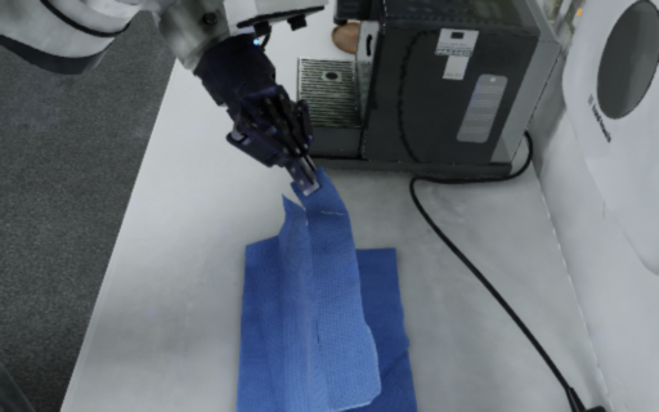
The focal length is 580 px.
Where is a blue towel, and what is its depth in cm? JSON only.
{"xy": [357, 349], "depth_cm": 51.2}
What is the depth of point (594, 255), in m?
0.68
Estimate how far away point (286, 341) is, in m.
0.62
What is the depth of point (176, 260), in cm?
70.5
